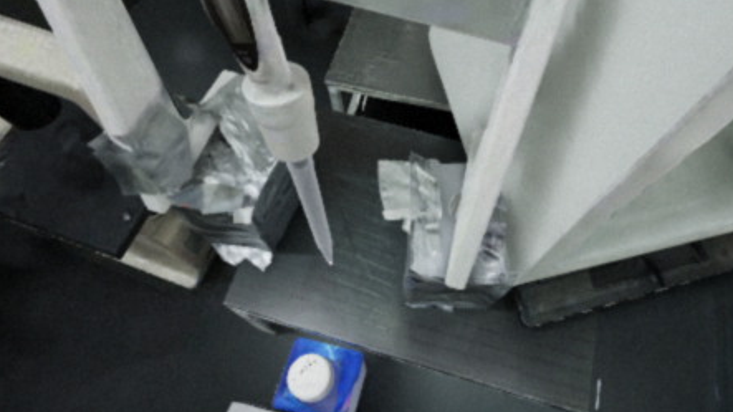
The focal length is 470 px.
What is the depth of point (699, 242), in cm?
54.0
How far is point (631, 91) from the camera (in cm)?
23.9
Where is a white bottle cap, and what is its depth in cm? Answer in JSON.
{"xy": [308, 388], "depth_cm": 41.9}
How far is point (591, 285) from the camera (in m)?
0.500
